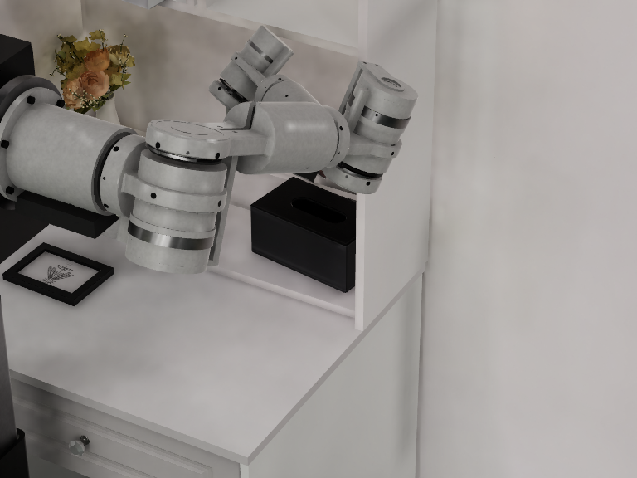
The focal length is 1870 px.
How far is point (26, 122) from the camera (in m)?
2.35
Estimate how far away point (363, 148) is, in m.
2.52
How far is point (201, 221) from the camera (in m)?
2.28
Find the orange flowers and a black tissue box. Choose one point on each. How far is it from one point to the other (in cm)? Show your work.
Orange flowers: pixel (98, 70), depth ≈ 325.8 cm
Black tissue box: pixel (295, 229), depth ≈ 316.4 cm
Gap across the image ≈ 44.1 cm
Depth gap = 325.8 - 316.4 = 9.4 cm
Straight-line distance = √(gap across the image² + depth gap²) = √(44.1² + 9.4²) = 45.1 cm
